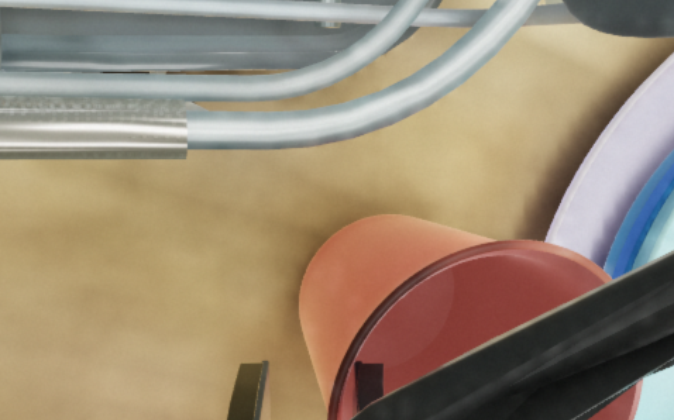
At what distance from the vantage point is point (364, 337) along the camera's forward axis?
0.485 feet

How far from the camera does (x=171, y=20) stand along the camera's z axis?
18.0cm

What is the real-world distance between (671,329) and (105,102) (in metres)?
0.074

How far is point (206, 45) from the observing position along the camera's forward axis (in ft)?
0.589

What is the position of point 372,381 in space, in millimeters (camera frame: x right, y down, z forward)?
(8, 38, 152)

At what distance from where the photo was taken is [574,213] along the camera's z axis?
247mm

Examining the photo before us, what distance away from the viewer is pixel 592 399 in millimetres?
33

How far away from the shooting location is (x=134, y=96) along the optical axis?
0.398 ft

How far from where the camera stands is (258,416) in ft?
0.450

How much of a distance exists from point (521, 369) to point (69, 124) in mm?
69

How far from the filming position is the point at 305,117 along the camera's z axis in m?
0.096

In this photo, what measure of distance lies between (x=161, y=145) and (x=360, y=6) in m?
0.085

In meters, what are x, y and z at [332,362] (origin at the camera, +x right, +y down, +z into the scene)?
(-0.001, 0.037, 0.165)

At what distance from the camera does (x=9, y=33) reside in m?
0.168

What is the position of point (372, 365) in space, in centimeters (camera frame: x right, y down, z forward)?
(0.8, 3.6, 16.1)

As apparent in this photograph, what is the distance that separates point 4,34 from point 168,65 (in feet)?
0.124
